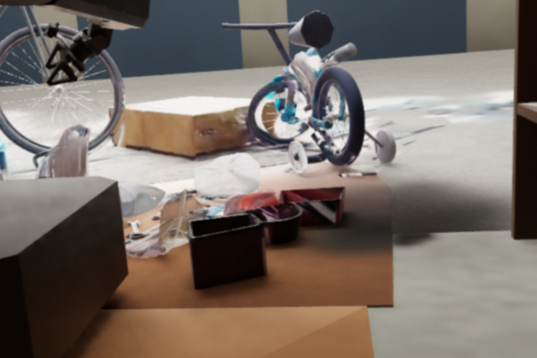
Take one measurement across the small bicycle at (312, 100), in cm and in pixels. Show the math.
Real size ≈ 54.7 cm
Opposite edges: (291, 23), (330, 162)
Size in pixels = sqrt((330 - 291)^2 + (162 - 23)^2) = 144 px
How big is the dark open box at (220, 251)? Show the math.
Real size ≈ 17.5 cm
Opposite edges: (189, 255), (265, 246)
Size in pixels = sqrt((265 - 189)^2 + (255 - 246)^2) = 77 px
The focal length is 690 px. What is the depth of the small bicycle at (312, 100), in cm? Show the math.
Depth = focal length * real size / size in pixels = 690 * 54.7 / 144 = 262.1 cm
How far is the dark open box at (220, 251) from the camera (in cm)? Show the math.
Depth = focal length * real size / size in pixels = 690 * 17.5 / 77 = 156.8 cm
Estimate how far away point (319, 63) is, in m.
2.641
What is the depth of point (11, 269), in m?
0.979
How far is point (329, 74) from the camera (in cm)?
249.6
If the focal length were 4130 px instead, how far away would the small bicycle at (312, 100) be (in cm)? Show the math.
Depth = focal length * real size / size in pixels = 4130 * 54.7 / 144 = 1568.8 cm
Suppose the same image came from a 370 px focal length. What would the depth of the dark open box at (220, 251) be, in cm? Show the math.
Depth = focal length * real size / size in pixels = 370 * 17.5 / 77 = 84.1 cm
